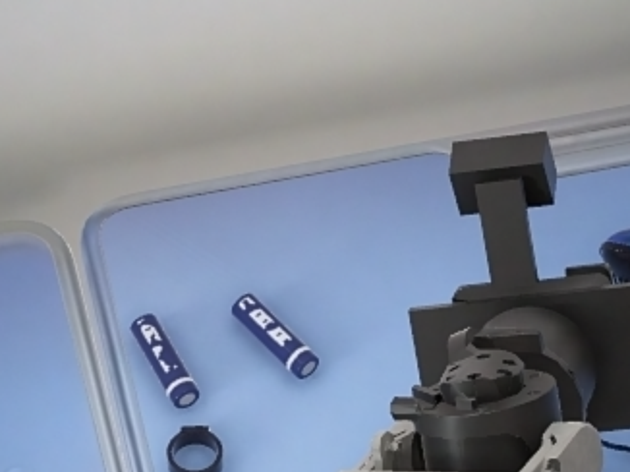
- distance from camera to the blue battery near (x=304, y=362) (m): 2.2
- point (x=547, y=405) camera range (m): 2.0
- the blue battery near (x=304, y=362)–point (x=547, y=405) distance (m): 0.3
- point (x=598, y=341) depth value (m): 2.1
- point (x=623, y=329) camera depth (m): 2.1
